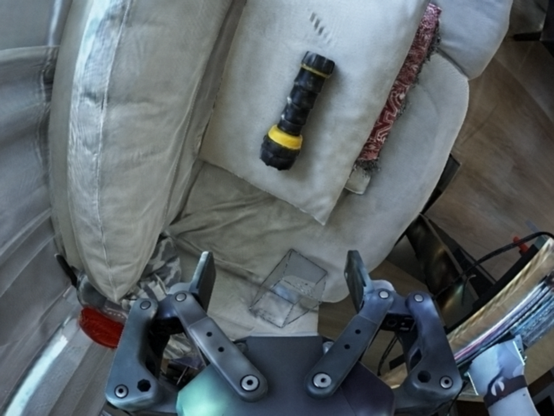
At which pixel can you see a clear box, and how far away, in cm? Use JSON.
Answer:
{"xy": [273, 301], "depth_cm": 87.3}

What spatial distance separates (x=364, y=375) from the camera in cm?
7.8

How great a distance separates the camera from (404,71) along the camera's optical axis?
41.6cm

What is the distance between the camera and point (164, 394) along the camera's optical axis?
0.072 m

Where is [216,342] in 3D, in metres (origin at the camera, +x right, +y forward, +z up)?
(-0.024, 0.087, -0.053)

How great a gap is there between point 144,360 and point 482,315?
2.113 ft

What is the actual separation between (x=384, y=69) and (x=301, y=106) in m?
0.158

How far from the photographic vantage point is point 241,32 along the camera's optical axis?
1.221 feet

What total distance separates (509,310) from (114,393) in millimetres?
708

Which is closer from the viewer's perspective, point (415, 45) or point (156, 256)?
point (415, 45)

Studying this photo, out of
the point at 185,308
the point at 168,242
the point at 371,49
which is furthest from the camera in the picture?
the point at 168,242

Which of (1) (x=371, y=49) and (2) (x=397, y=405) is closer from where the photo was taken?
(2) (x=397, y=405)

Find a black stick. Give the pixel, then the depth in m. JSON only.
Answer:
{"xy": [63, 261], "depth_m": 0.573}

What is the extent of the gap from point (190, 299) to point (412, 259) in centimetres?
115.6

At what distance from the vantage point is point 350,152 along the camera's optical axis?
469 millimetres

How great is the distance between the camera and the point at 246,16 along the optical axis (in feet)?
1.168

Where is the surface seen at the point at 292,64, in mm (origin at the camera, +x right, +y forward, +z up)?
(25, 366, 233)

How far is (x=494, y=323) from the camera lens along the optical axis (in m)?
0.404

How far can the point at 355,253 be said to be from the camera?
0.486ft
